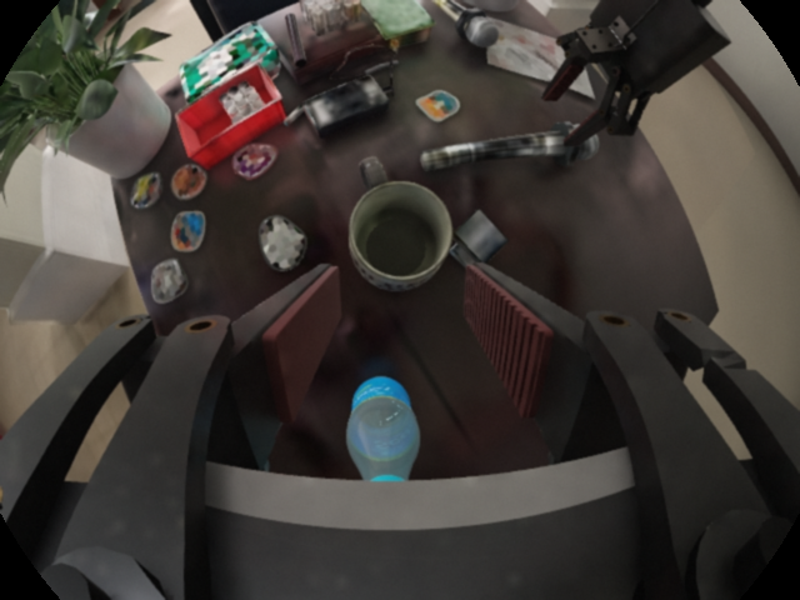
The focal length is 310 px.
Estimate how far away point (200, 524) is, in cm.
1.5
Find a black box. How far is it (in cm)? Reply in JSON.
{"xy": [356, 106], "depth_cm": 35.2}
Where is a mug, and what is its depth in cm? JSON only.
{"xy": [415, 234], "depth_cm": 36.1}
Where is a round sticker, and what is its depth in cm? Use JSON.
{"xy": [188, 180], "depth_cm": 35.1}
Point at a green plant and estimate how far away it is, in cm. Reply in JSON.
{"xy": [121, 105], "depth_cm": 23.1}
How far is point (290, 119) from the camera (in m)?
0.36
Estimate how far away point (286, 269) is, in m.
0.36
